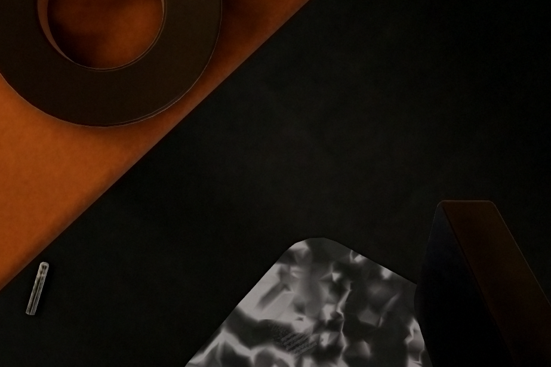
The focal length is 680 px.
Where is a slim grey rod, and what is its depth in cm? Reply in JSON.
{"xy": [42, 270], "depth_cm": 75.5}
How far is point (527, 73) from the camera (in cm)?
78.6
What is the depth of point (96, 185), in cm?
20.6
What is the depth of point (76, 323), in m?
0.772
